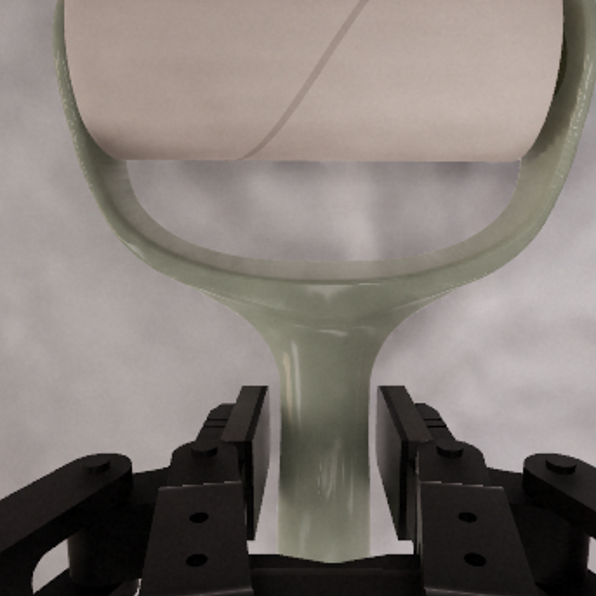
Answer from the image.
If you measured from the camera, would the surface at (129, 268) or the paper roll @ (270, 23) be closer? The paper roll @ (270, 23)
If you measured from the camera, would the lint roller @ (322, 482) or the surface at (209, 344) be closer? The lint roller @ (322, 482)
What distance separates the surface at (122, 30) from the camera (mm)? About 112 mm
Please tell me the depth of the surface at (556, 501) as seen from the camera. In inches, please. About 3.6 in
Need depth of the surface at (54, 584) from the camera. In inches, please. About 3.9 in
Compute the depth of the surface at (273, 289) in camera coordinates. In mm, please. About 118 mm
